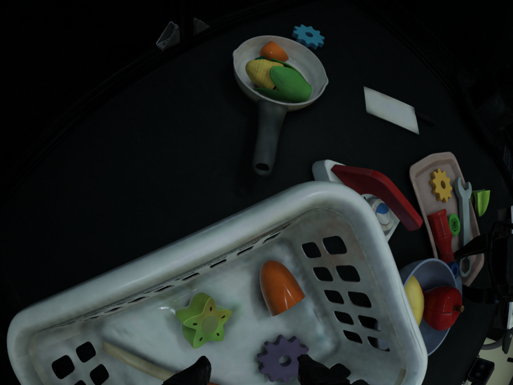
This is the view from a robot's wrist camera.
(1) How much farther forward along the approach axis is the orange toy at (272, 287) than the fingertips? A rough figure will do.
Solution: It's 0.09 meters.
(2) Which direction along the image's vertical axis must the gripper shift to point at the white cleaver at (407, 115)?
Solution: Head up to aim at the white cleaver.
(3) Gripper-to-purple toy at (273, 373) alignment offset, please. A rough figure will do.
Solution: Shift it 0.02 meters to the right and 0.11 meters down.
(4) The orange toy at (272, 287), relative to the gripper: left side or right side?
Solution: Easy: right.
(5) In the wrist view, how should the gripper be shifted to sit in line with the spot at pixel (5, 144)? A rough figure will do.
Solution: Move the gripper 0.28 meters to the left and 0.12 meters up.
(6) I want to touch the spot at pixel (10, 229). How should I move, in my own frame? A rough figure will do.
Solution: I'd say 0.30 meters to the left, 0.02 meters up and 0.09 meters forward.
(7) Check whether the green toy at (210, 326) sits less than 0.13 meters away from the jaw tips.
Solution: Yes.
